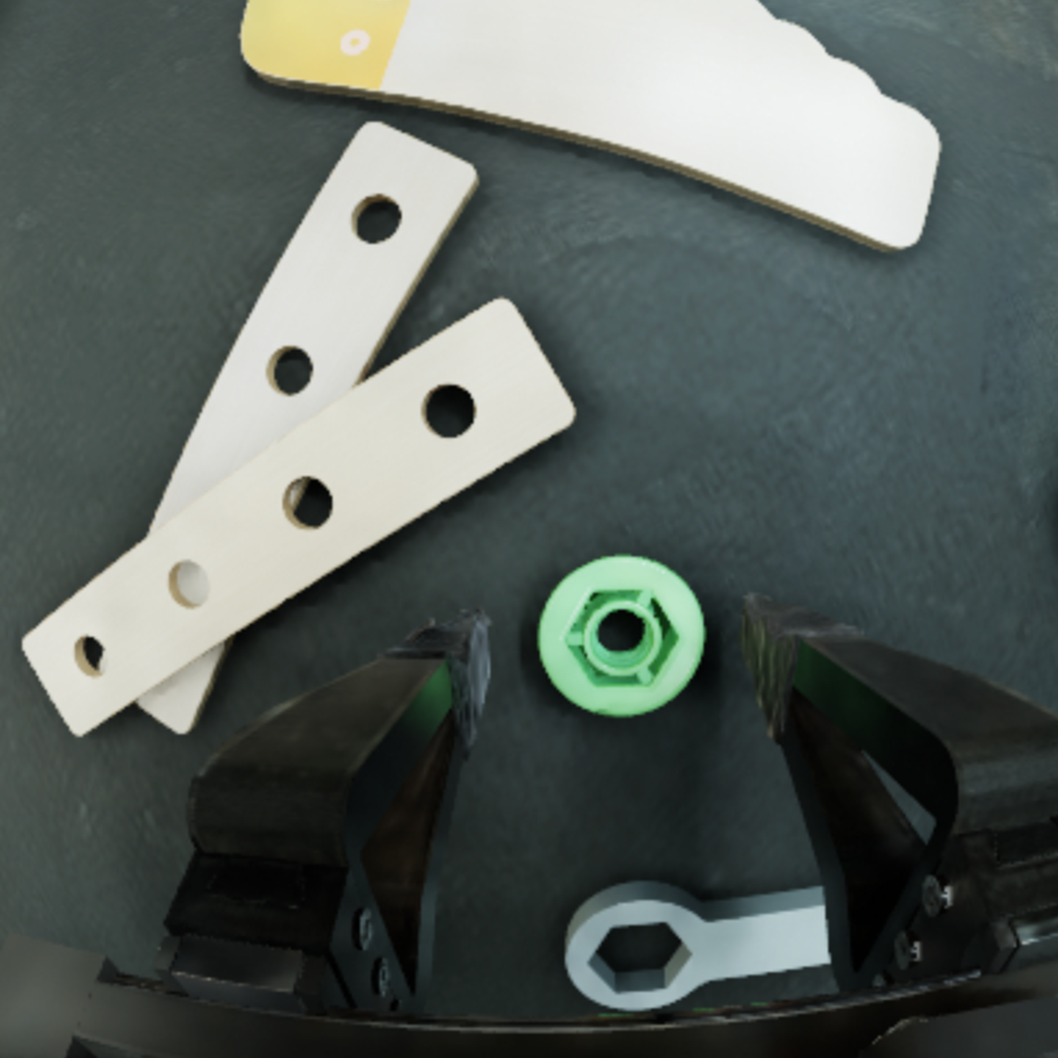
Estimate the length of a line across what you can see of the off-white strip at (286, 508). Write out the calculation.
Physical size ≈ 3.0 cm
Edges: (253, 457), (327, 572)
Size in the image = √((327 − 253)² + (572 − 457)²) = 137 px
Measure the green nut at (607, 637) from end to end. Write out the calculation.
Physical size ≈ 3.4 cm
Edges: (538, 637), (703, 637)
Size in the image = 703 − 538 = 165 px
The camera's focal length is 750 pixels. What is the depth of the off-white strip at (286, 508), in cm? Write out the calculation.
Distance from the camera = focal length × physical size ÷ size in the image = 750 × 3.0 ÷ 137 = 16.4 cm
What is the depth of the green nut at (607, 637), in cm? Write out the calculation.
Distance from the camera = focal length × physical size ÷ size in the image = 750 × 3.4 ÷ 165 = 15.5 cm
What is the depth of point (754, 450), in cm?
15.7
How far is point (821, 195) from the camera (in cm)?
14.0
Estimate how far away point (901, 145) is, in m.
0.14
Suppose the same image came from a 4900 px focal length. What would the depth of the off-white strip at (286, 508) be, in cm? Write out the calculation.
Distance from the camera = focal length × physical size ÷ size in the image = 4900 × 3.0 ÷ 137 = 107.3 cm
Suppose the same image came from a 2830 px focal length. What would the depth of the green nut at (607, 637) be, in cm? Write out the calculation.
Distance from the camera = focal length × physical size ÷ size in the image = 2830 × 3.4 ÷ 165 = 58.3 cm
